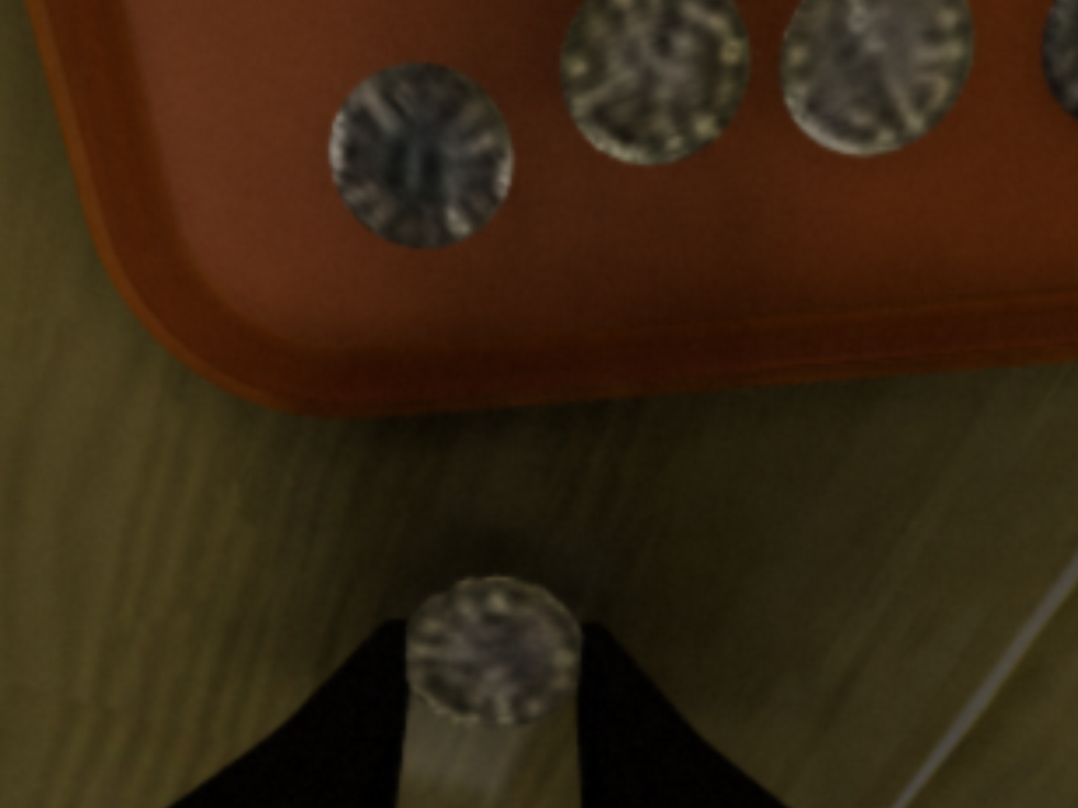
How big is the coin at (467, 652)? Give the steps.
Actual span ≈ 2.4 cm
Edges: (406, 652), (581, 652)
Span in the image = 581 − 406 = 175 px
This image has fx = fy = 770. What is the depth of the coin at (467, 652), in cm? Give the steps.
Distance from the camera = focal length × actual span / span in the image = 770 × 2.4 / 175 = 10.6 cm
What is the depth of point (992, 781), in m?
0.152
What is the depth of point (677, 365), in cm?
11.2
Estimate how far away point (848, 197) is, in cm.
11.0
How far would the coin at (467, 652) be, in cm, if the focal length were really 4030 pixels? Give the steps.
Distance from the camera = focal length × actual span / span in the image = 4030 × 2.4 / 175 = 55.3 cm
